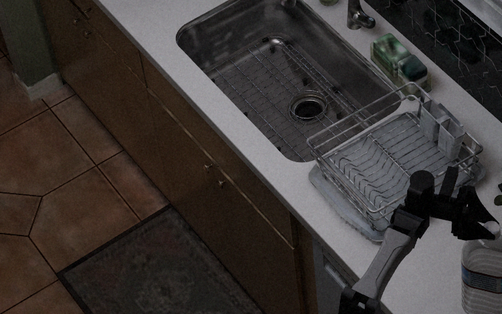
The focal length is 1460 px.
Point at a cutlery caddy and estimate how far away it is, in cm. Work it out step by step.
Location: (433, 126)
Edge pixels: (421, 107), (460, 147)
Size in pixels = √((460 - 421)² + (147 - 107)²) = 56 px
Real size ≈ 15.7 cm
Depth = focal length · real size / size in pixels = 1460 · 15.7 / 56 = 409.3 cm
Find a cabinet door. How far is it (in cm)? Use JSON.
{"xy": [138, 125], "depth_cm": 504.1}
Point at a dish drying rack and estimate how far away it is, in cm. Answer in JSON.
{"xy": [363, 208], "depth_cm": 385.8}
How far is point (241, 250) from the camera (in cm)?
472.8
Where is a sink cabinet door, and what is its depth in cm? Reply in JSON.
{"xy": [179, 164], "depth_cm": 484.2}
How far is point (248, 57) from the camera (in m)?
4.729
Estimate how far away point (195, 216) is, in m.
5.006
